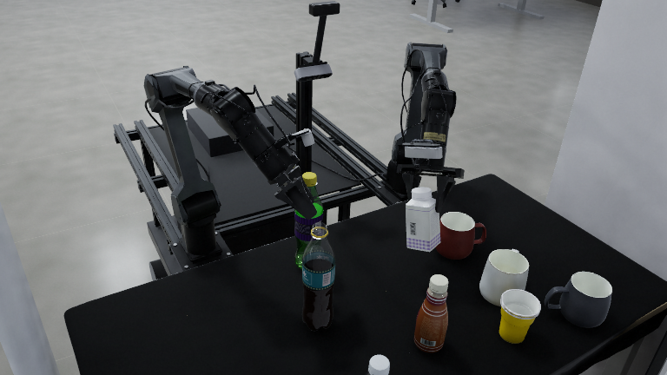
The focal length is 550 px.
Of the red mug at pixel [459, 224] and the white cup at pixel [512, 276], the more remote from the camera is the red mug.
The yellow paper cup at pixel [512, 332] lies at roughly 106.6 centimeters from the camera.
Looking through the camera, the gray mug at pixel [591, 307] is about 108.6 centimeters away.
